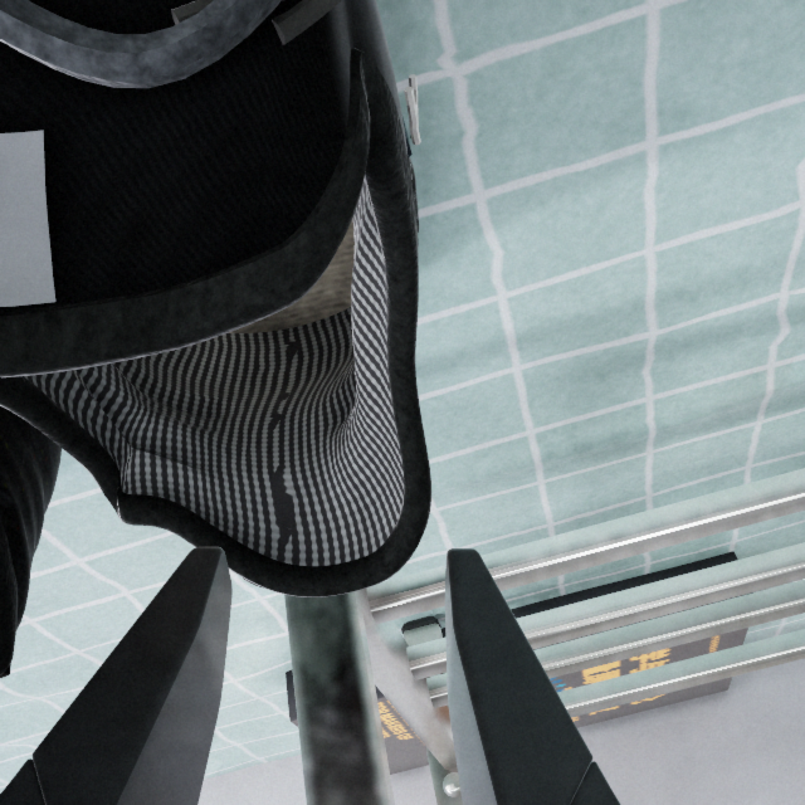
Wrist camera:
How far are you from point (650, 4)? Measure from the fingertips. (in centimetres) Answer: Around 15.0 cm.
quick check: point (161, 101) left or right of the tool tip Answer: Left.
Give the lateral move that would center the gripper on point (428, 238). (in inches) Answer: Right by 0.6 in.
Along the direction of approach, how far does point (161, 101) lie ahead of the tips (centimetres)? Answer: Around 1.4 cm.
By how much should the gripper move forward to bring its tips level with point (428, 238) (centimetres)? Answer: Around 13.3 cm.
